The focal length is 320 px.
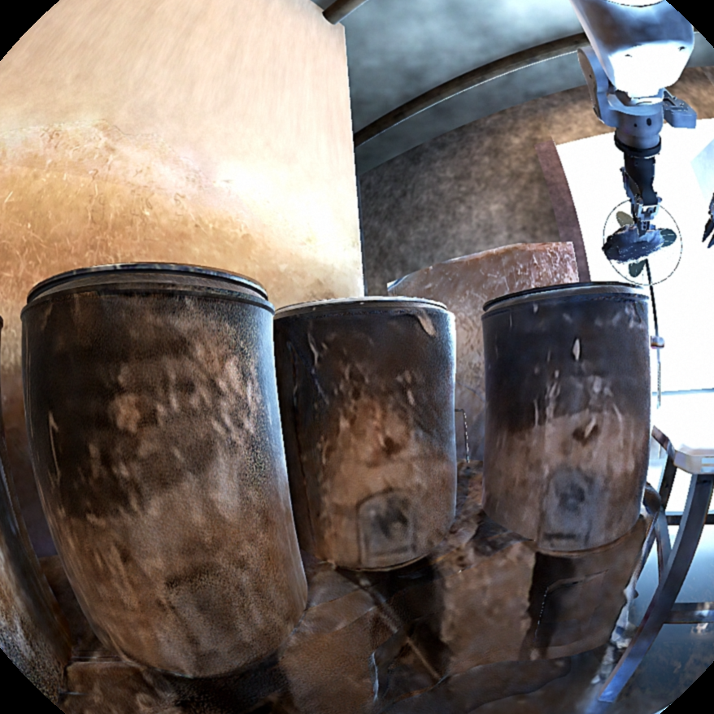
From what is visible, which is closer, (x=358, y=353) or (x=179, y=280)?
(x=179, y=280)

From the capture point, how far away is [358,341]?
50.1 centimetres

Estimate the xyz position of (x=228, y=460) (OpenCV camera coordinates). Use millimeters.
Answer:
(-134, 108, 305)

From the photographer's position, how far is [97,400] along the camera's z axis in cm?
22.6

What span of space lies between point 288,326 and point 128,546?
40.4 centimetres

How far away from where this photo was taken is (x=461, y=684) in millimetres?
418

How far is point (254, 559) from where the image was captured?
0.307m

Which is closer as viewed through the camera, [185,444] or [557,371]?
[185,444]

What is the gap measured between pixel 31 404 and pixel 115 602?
0.232 metres

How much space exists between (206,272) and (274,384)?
0.181m

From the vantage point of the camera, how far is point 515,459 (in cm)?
53.0

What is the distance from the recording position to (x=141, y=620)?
0.685ft

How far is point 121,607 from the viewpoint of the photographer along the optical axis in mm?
206

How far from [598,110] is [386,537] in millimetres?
701

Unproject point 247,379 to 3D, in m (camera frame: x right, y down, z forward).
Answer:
(-0.124, 0.025, 0.349)

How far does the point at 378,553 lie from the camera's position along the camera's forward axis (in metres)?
0.494
